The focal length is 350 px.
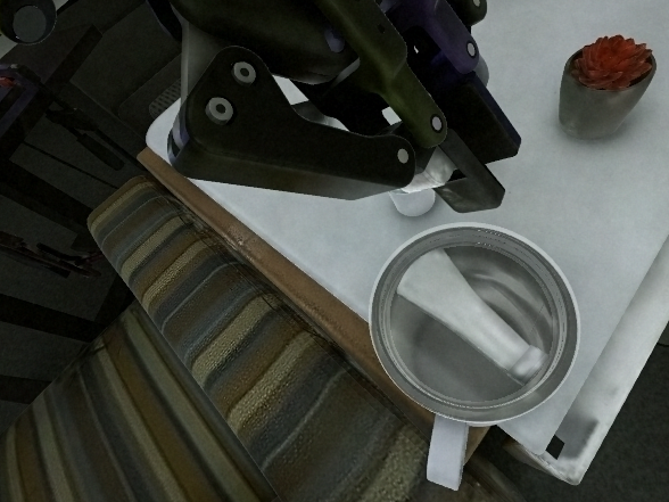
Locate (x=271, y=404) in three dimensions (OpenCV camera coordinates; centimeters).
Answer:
(-5.6, 14.1, 33.2)

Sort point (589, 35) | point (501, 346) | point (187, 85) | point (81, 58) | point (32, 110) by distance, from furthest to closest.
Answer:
point (81, 58) → point (32, 110) → point (589, 35) → point (501, 346) → point (187, 85)

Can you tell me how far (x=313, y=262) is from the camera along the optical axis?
0.32m

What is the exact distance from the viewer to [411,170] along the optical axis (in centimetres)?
9.5

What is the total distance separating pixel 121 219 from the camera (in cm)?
55.5

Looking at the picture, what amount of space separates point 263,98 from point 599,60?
0.29 metres

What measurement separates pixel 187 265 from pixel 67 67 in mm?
464

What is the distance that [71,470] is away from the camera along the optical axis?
0.60 meters

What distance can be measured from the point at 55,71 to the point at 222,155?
75.6cm

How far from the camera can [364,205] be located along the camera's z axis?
33.3 cm

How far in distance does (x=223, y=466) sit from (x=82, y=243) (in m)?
1.27

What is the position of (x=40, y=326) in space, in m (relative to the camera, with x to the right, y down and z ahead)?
(-0.766, 0.197, 1.014)

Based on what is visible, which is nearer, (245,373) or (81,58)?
(245,373)

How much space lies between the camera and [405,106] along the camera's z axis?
96 mm

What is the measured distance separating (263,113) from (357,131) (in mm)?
47

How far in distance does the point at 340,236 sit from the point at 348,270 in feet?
0.12

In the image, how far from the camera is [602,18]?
1.101ft

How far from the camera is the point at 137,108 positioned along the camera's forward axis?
1103 millimetres

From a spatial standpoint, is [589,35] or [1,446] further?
[1,446]

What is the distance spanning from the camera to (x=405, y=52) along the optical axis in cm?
9.1

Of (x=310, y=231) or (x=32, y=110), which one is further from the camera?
(x=32, y=110)

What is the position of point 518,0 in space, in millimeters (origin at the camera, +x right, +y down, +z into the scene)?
(223, -302, 394)

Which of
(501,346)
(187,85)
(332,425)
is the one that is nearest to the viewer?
(187,85)
